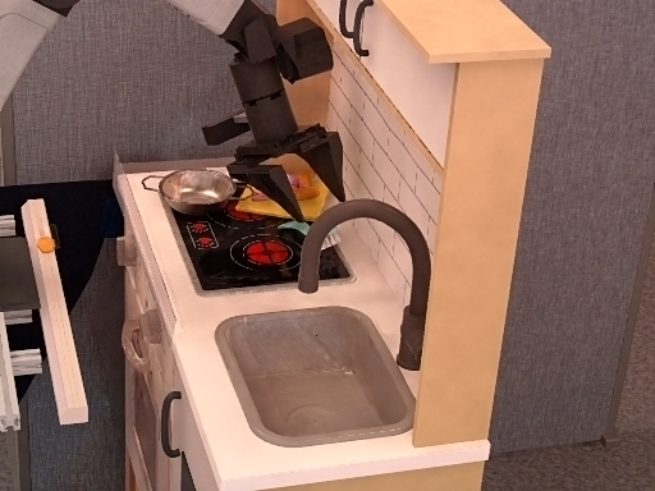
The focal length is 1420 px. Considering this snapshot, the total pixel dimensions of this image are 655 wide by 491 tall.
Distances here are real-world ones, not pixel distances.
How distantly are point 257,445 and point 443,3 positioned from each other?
0.472 meters

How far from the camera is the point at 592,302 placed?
7.766 ft

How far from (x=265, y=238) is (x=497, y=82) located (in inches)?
23.42

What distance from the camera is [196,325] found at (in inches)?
63.27

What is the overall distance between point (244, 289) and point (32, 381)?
1.972ft

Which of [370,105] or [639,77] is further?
[639,77]

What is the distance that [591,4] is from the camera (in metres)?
2.085

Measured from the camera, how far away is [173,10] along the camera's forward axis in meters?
1.911

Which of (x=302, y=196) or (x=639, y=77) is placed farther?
(x=639, y=77)

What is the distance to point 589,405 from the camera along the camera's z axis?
248.1 cm

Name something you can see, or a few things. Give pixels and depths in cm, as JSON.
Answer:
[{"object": "tap spout", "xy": [398, 221], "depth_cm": 148.1}, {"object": "silver metal pan", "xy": [205, 189], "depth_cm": 187.3}]

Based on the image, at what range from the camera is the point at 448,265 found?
1.334 metres

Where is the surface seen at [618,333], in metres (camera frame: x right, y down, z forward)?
(0.495, 0.149, 2.417)

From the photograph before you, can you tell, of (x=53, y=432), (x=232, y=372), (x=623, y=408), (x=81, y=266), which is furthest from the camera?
(x=623, y=408)

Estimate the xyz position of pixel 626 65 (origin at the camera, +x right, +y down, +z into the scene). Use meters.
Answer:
(0.453, -0.272, 2.154)

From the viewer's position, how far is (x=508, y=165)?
1.297 m

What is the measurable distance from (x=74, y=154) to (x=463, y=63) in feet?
2.885

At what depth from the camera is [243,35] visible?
167.1 centimetres
